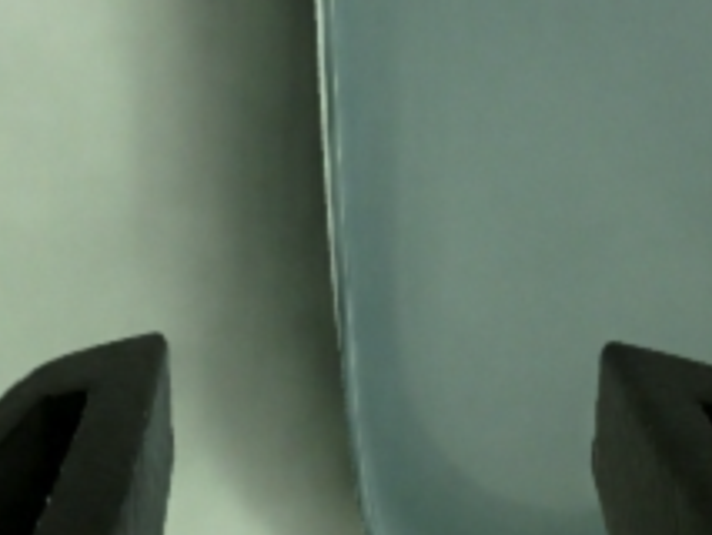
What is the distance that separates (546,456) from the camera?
0.509 feet

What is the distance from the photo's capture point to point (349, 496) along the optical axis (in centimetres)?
14.8

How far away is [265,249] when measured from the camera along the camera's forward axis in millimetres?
134

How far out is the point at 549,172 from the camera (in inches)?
5.64

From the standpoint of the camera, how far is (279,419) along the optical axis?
0.141 meters

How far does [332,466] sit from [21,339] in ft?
0.126

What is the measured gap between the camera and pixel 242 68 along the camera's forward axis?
12.7cm

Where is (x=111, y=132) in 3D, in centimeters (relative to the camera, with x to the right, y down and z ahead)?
(-2.3, -1.3, 12.3)

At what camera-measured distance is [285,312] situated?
137 mm

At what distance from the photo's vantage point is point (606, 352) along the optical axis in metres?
0.082

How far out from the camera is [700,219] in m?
0.155

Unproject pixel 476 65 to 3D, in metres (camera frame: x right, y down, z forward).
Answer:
(0.012, -0.021, 0.135)

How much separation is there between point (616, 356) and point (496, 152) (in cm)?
6.1

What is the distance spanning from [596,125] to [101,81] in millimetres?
54

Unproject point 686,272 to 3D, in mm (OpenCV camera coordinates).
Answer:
(38, 1, 156)

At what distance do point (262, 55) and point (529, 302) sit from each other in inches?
1.66
